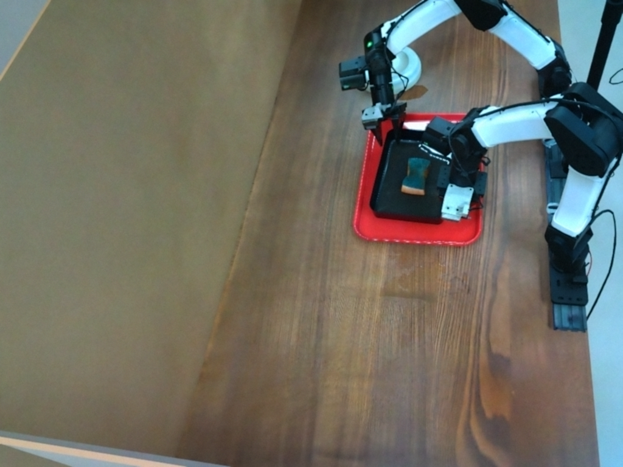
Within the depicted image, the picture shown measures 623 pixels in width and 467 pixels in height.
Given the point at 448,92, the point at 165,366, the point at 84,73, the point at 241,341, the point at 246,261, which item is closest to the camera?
the point at 84,73

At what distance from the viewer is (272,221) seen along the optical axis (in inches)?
56.05

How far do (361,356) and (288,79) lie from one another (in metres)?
0.906

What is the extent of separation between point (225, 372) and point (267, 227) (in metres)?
0.381

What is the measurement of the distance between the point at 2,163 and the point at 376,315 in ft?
2.644

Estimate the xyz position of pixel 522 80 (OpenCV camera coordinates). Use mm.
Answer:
(578, -418, 1519)

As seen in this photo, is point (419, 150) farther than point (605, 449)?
No

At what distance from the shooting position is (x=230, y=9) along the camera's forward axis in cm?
132.9

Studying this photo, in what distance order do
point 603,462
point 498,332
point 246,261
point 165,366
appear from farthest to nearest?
1. point 603,462
2. point 246,261
3. point 498,332
4. point 165,366

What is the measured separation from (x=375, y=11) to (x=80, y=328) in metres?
1.395

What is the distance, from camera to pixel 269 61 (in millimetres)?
1603

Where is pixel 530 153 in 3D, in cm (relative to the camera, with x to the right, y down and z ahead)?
(54.7, -20.0, 138.7)

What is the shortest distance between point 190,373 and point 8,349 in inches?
20.79

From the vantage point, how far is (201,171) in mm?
1211

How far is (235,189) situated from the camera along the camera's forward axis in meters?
1.395

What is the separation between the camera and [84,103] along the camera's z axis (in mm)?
827

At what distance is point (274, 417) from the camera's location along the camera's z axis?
3.792 feet

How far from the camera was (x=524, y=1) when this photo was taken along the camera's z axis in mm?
1686

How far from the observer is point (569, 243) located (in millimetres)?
1079

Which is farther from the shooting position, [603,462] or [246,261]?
[603,462]

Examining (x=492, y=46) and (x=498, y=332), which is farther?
(x=492, y=46)

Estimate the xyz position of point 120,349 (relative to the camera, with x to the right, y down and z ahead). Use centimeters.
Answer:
(-32.3, 19.7, 94.3)

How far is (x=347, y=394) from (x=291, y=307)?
0.241 m
